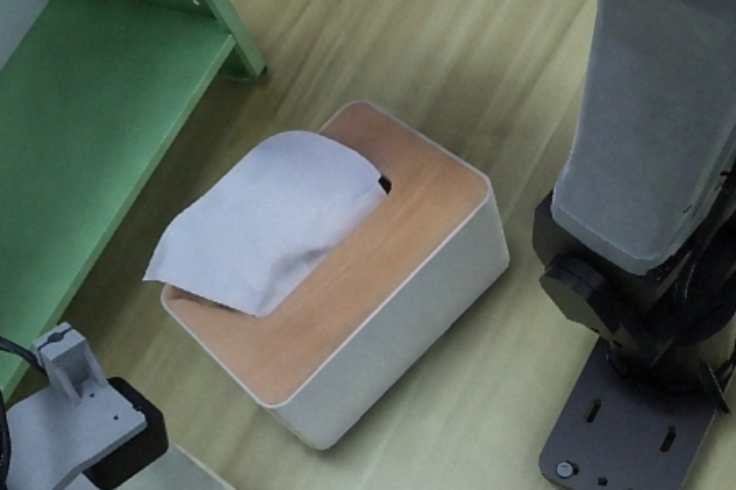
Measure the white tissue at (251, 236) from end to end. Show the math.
Physical size ≈ 12.3 cm
Opposite edges: (196, 293), (342, 145)
Size in the image = √((342 - 196)² + (293 - 145)²) = 208 px
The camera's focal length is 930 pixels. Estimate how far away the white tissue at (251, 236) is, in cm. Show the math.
Depth = focal length · physical size / size in the image = 930 · 12.3 / 208 = 55.0 cm
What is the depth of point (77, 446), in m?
0.418
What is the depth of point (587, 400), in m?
0.516
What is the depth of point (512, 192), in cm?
61.1
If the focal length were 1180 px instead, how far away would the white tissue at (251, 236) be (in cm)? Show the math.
Depth = focal length · physical size / size in the image = 1180 · 12.3 / 208 = 69.8 cm
